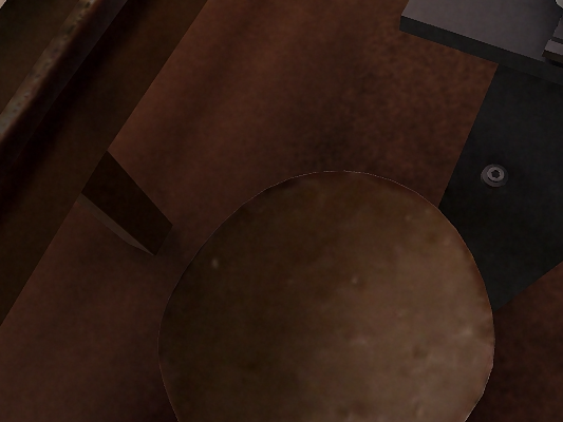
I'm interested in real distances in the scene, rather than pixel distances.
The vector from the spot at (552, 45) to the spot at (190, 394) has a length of thirty-one centimetres.
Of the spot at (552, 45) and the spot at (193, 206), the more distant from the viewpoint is the spot at (193, 206).
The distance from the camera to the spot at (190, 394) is thirty-nine centimetres.
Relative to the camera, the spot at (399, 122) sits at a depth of one hundred seven centimetres.
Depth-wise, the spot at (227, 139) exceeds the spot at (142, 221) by seventeen centimetres.
